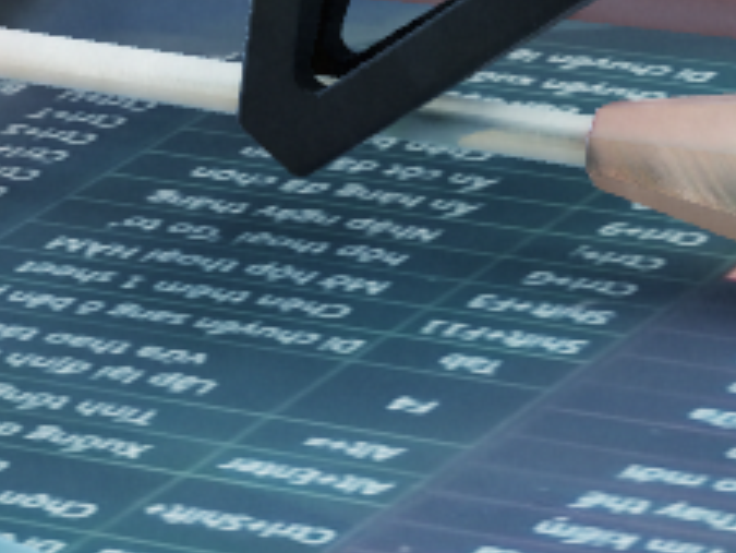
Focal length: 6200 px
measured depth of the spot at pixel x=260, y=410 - 35.2 in
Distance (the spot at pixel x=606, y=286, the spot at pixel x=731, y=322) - 1.0 in
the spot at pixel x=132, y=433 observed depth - 35.0 in
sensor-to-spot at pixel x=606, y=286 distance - 36.9 in
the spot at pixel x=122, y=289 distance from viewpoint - 37.2 in
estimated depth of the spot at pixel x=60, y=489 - 34.2 in
